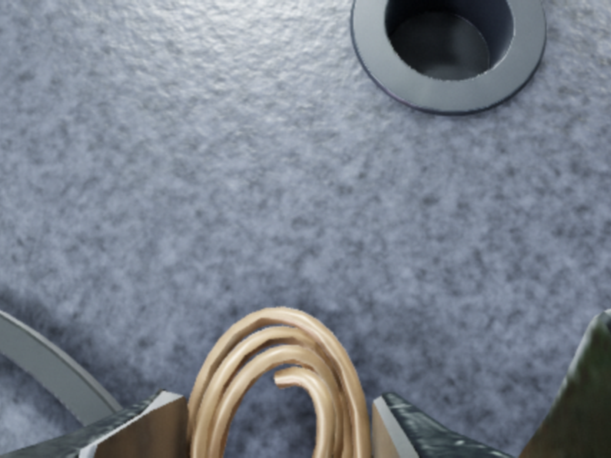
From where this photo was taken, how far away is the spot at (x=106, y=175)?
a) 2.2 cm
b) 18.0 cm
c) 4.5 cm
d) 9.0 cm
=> b
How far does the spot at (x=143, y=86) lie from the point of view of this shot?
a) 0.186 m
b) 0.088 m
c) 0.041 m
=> a
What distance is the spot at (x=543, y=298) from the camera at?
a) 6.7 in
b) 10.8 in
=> a
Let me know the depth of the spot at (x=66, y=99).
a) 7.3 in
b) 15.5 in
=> a
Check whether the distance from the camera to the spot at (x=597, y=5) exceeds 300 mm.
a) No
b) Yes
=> a
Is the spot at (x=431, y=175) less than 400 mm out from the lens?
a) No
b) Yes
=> b
